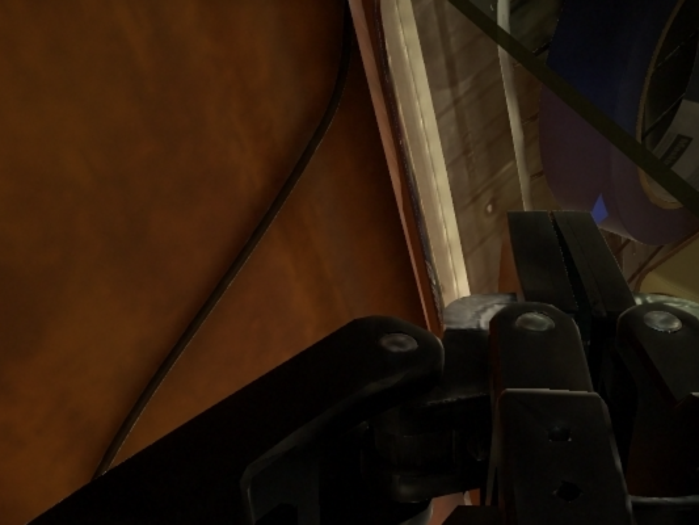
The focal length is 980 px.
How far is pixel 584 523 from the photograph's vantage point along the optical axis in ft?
0.28

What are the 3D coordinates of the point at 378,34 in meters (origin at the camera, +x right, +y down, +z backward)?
(0.008, -0.063, -0.270)

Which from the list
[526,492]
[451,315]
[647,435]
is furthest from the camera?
[451,315]

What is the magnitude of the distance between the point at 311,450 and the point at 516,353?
1.14 inches

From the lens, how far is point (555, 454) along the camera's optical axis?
95mm

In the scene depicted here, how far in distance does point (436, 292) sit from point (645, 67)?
10.1 cm

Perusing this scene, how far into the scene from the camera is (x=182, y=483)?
0.319 ft

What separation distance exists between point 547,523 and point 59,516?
45 millimetres

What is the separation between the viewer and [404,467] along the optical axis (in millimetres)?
126

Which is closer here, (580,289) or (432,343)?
(432,343)

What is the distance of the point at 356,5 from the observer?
278mm

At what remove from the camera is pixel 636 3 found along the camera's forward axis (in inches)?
10.40

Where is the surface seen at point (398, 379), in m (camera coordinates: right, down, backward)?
(0.006, 0.014, -0.116)

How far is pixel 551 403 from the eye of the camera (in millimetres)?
102

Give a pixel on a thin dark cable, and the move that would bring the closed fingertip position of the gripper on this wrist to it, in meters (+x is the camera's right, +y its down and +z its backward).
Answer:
(146, 395), offset (-0.098, 0.042, -0.139)

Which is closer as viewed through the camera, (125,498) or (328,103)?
(125,498)

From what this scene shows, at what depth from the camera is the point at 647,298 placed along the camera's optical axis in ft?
0.47

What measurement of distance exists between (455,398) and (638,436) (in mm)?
23
